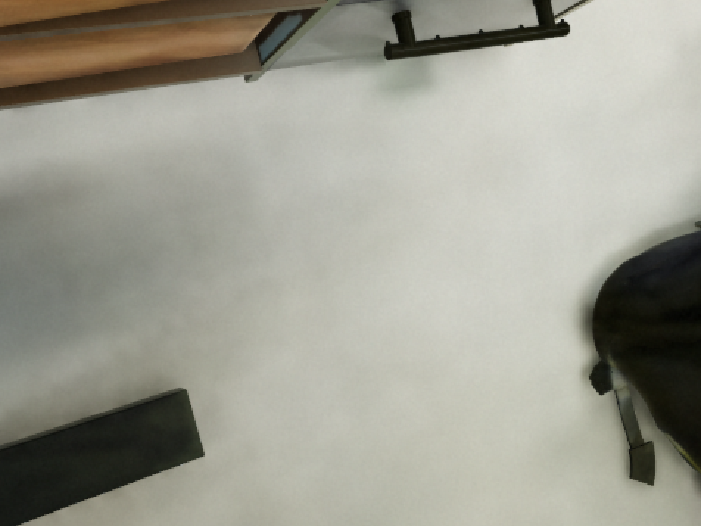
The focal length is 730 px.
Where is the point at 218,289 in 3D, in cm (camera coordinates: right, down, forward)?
(-13.2, 2.7, 73.1)

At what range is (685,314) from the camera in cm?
83.4

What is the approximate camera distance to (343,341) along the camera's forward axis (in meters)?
0.78

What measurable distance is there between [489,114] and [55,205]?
19.72 inches

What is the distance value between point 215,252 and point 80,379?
0.17 m

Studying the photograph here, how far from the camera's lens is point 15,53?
55.1cm

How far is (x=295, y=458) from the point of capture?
0.75 m

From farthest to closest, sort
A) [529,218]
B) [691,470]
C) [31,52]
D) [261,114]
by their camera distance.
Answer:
[691,470], [529,218], [261,114], [31,52]

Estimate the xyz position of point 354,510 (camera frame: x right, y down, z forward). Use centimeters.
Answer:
(0.4, 26.6, 77.5)

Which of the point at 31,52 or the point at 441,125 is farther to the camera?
the point at 441,125

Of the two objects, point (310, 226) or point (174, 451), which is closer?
point (174, 451)

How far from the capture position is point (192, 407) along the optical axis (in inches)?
28.02

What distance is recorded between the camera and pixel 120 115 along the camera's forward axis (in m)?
0.70

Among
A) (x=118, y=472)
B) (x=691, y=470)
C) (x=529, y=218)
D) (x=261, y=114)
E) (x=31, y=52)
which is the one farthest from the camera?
(x=691, y=470)

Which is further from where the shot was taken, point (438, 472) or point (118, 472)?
point (438, 472)

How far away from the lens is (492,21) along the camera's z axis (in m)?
0.76

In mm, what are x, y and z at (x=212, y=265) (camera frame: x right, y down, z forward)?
(-137, 3, 730)

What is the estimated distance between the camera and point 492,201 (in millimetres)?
877

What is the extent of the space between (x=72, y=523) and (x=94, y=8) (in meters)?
0.45

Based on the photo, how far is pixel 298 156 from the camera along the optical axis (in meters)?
0.78

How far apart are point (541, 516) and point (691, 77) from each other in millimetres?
636

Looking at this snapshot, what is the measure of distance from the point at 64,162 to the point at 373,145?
322mm

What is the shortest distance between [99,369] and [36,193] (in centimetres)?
17.0
